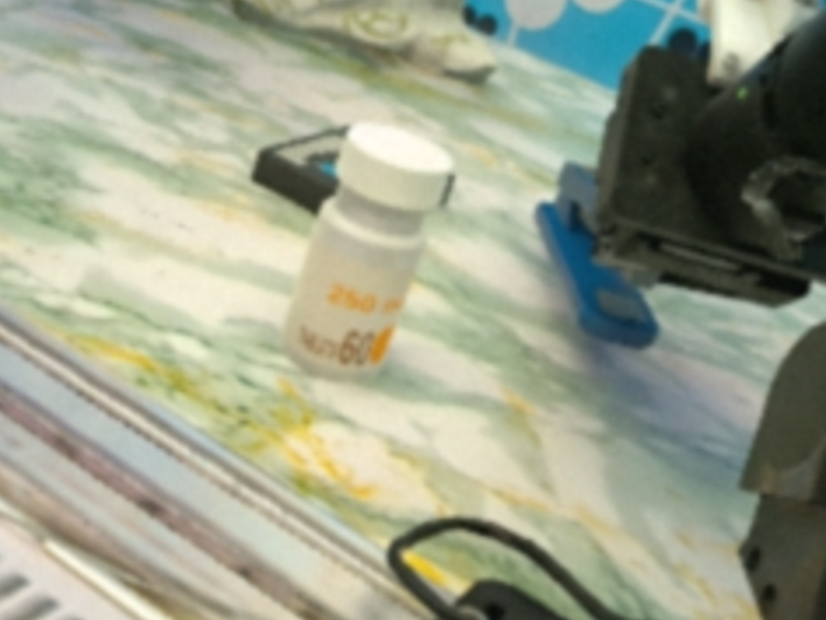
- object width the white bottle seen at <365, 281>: 39 millimeters
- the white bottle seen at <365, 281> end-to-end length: 69 millimeters
